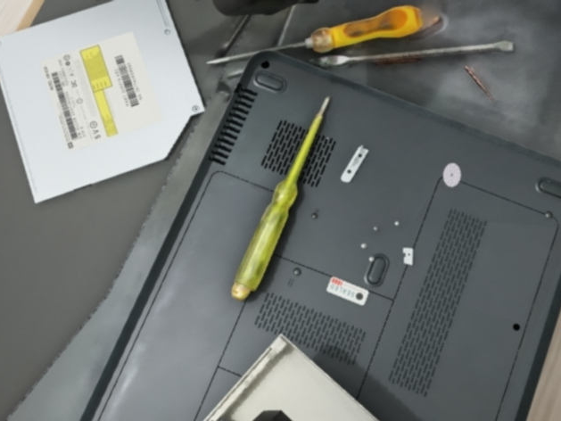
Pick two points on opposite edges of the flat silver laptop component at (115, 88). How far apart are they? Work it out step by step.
Real span ≈ 13.0 cm
Edge pixels: (11, 122), (189, 65)
Span in the image = √((189 − 11)² + (122 − 65)²) = 187 px
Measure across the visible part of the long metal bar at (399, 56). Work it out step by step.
Real span ≈ 14.6 cm
Edge pixels: (314, 63), (512, 47)
Span in the image = √((512 − 314)² + (63 − 47)²) = 199 px
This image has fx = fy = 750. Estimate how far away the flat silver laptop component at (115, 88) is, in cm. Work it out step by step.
Depth = focal length × real span ÷ span in the image = 750 × 13.0 ÷ 187 = 52.1 cm
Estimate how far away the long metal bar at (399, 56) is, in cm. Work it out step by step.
Depth = focal length × real span ÷ span in the image = 750 × 14.6 ÷ 199 = 55.0 cm
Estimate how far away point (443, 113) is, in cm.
53.7
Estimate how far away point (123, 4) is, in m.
0.551
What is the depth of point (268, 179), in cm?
48.0
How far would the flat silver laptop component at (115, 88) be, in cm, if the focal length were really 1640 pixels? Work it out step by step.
Depth = focal length × real span ÷ span in the image = 1640 × 13.0 ÷ 187 = 114.0 cm
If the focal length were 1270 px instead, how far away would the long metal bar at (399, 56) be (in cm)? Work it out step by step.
Depth = focal length × real span ÷ span in the image = 1270 × 14.6 ÷ 199 = 93.2 cm
